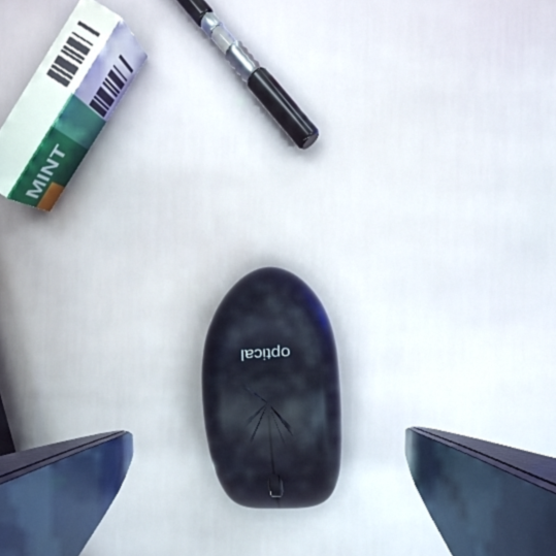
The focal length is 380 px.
1. Depth comparison between the black pen at column 209, row 22 and the black computer mouse at column 294, row 377: which is farther?
black pen
2. Depth comparison between the point at column 22, row 154 and the point at column 146, row 41: which is farther?
point at column 146, row 41
3. Depth of the point at column 153, row 519 from the viewer (m)?
0.186
4. How far from the camera would you say the point at column 80, row 366 is (m)?
0.193
